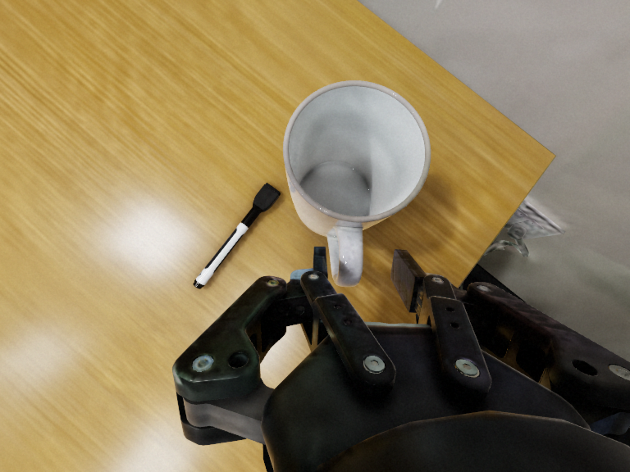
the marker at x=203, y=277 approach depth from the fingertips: 69 mm.
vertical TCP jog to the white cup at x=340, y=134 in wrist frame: Up by 75 mm.
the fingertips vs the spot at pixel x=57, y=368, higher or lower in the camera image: Higher.
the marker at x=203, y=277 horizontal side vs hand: Left.
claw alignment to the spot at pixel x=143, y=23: Left by 215 mm and up by 189 mm.
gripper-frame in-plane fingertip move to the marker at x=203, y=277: Left by 133 mm and down by 52 mm.
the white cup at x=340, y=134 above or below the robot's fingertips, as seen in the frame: Above.
